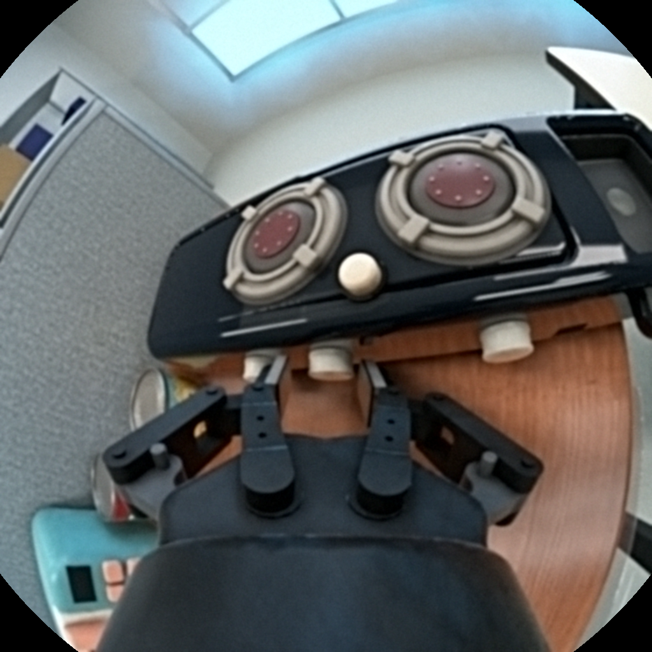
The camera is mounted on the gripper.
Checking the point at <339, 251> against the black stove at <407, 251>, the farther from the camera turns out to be the point at <339, 251>.
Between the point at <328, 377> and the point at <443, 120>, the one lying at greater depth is the point at <443, 120>.
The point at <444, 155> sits 5.2 inches from the camera.
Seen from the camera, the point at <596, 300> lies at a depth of 3.3 inches.
